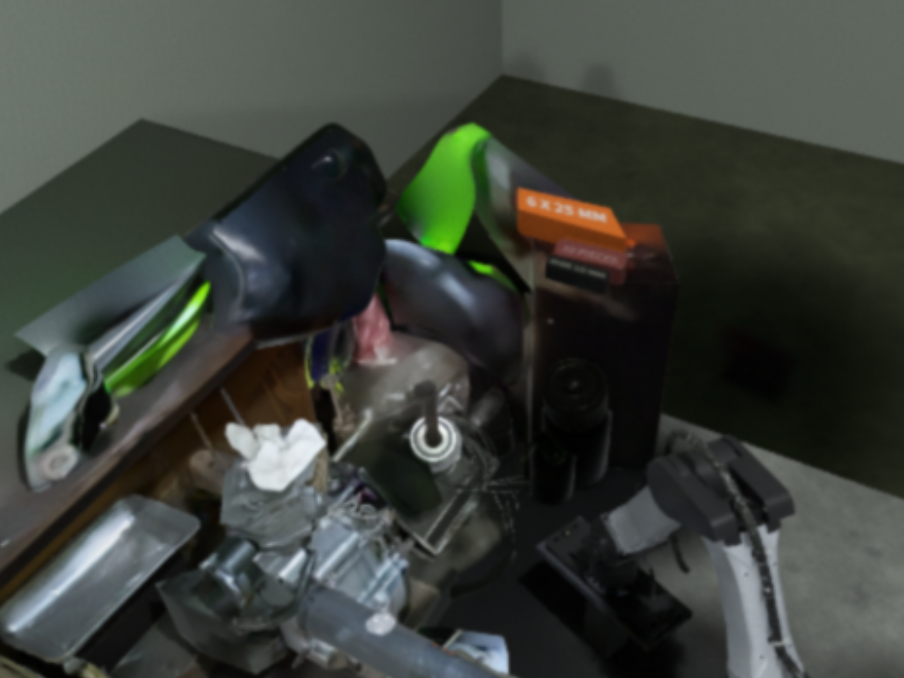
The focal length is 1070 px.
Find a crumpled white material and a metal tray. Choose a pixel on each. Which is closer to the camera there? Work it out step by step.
Crumpled white material: pixel (273, 474), depth ≈ 133.3 cm
Metal tray: pixel (43, 616), depth ≈ 151.3 cm
Comparison: 133.3 < 151.3
Closer: crumpled white material
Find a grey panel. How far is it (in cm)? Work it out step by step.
Pixel: (143, 283)
Opposite edges: (99, 278), (140, 341)
Size in the image = √((140 - 99)² + (341 - 278)²) = 75 px
True size ≈ 8.7 cm
Depth = focal length × true size / size in the image = 1070 × 8.7 / 75 = 124.1 cm
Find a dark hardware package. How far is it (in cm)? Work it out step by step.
Pixel: (599, 281)
Opposite edges: (545, 265), (609, 283)
Size in the image = √((609 - 545)² + (283 - 265)²) = 66 px
True size ≈ 9.5 cm
Depth = focal length × true size / size in the image = 1070 × 9.5 / 66 = 154.0 cm
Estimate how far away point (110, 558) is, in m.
1.580
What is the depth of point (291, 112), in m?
2.131
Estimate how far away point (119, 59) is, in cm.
169.9
